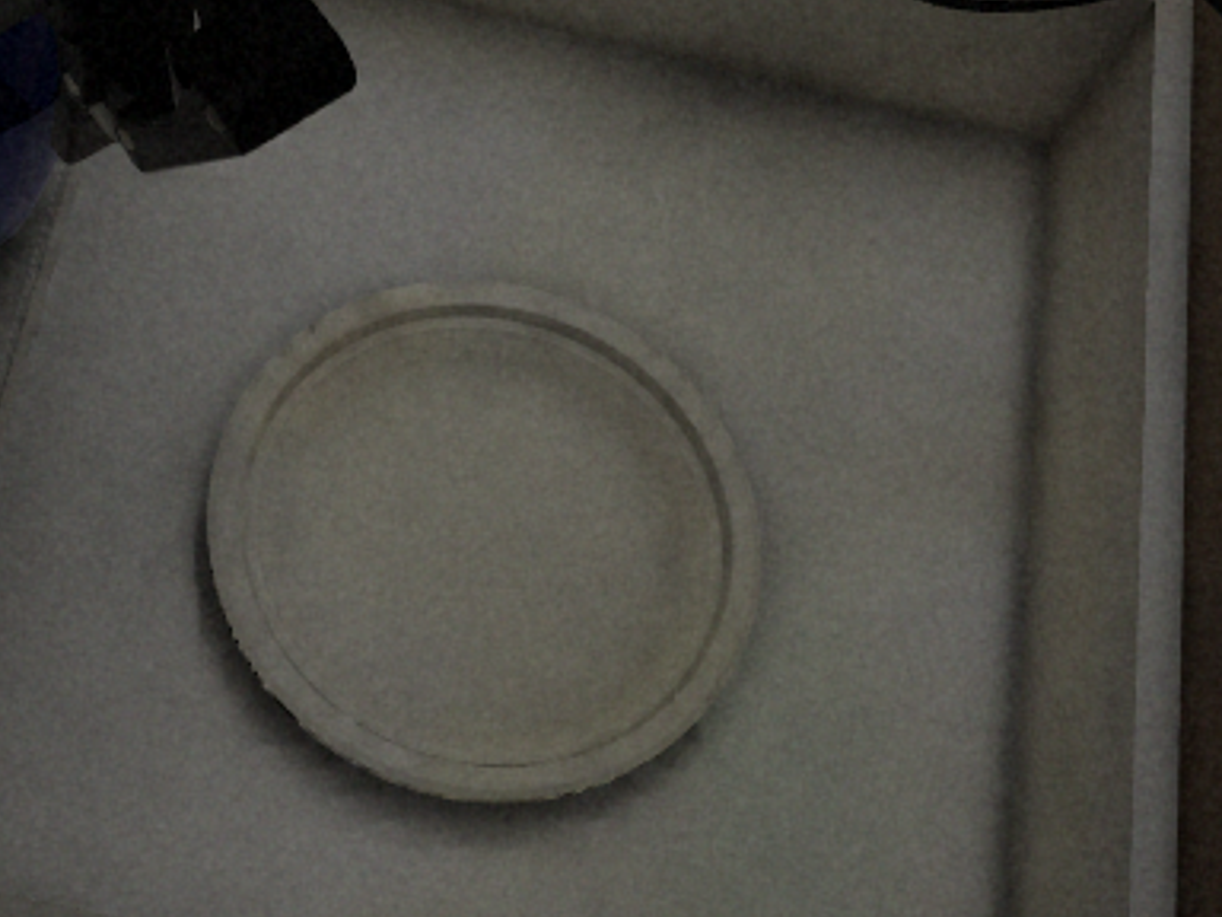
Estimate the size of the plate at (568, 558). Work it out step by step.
Physical span ~ 17.6 cm
Opposite edges: (207, 541), (760, 541)
Apparent span = 760 - 207 = 553 px
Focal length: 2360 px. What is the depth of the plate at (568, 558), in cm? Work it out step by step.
Depth = focal length * physical span / apparent span = 2360 * 17.6 / 553 = 75.1 cm
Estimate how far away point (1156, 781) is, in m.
0.657
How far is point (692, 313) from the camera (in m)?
0.813
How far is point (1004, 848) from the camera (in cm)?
74.0
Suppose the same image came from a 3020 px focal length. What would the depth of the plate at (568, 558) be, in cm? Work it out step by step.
Depth = focal length * physical span / apparent span = 3020 * 17.6 / 553 = 96.1 cm
